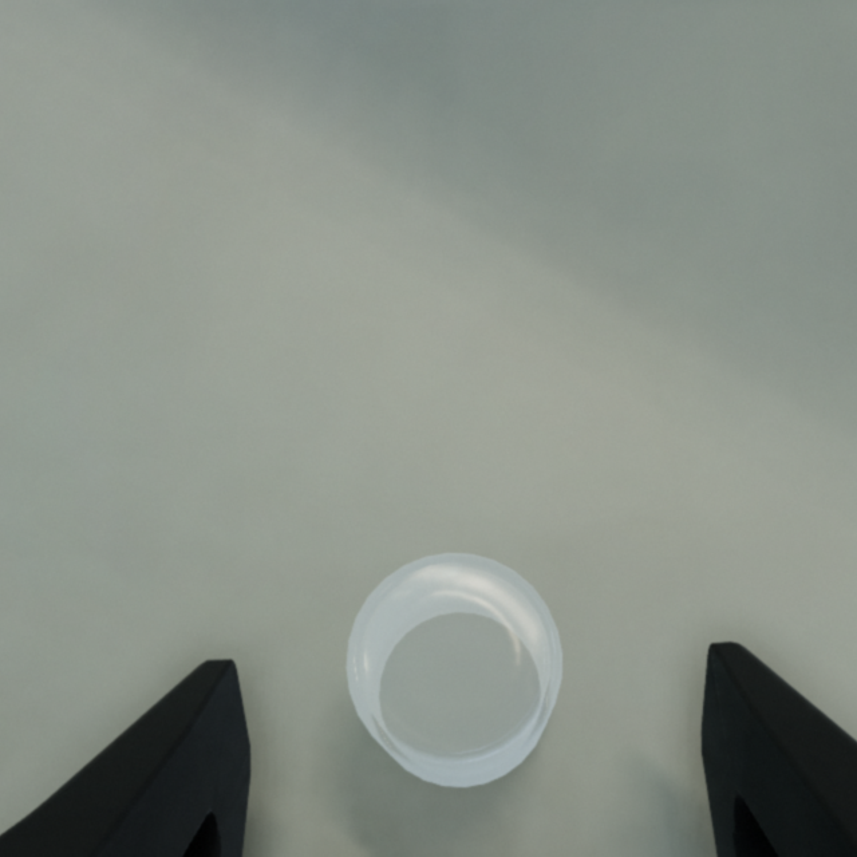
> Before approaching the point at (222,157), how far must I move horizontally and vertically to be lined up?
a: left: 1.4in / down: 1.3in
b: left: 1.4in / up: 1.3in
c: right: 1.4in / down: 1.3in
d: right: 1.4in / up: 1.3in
b
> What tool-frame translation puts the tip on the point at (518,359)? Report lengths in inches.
Right: 0.3in / up: 0.5in / forward: 1.9in.
